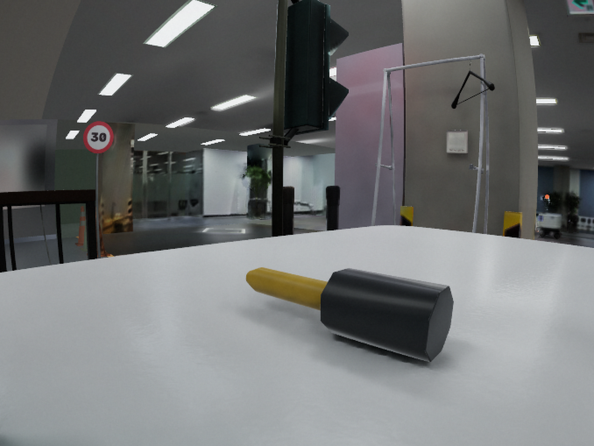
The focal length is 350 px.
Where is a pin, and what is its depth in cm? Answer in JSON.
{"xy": [348, 313], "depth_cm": 7.8}
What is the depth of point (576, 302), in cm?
10.7
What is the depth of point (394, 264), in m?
0.177
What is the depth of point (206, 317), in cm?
9.7
